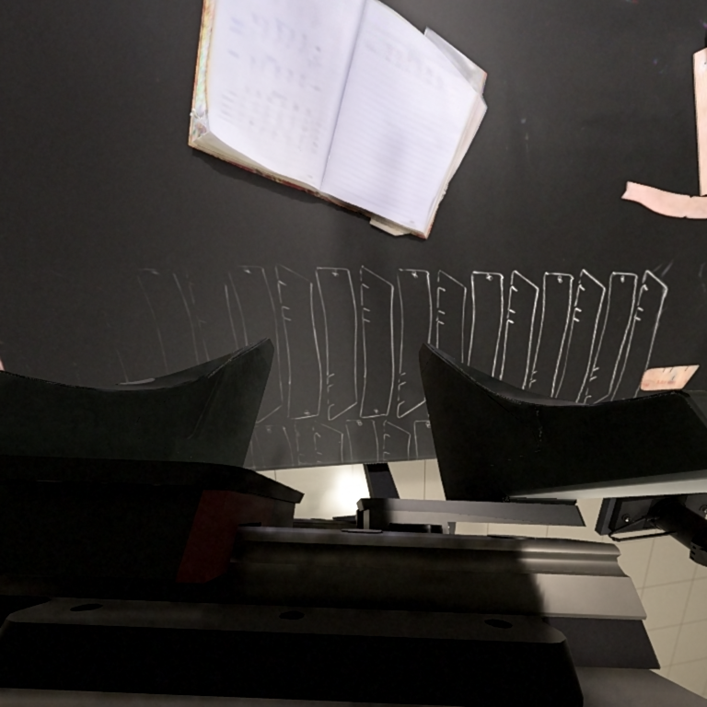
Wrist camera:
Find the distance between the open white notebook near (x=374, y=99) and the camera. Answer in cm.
30.3cm.

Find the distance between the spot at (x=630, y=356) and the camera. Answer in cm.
44.2cm.

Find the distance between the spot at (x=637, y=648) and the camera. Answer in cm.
2.6cm.

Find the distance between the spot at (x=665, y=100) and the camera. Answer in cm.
34.7cm.

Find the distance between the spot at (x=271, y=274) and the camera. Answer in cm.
35.0cm.

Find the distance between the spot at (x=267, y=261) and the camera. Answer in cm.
34.5cm.

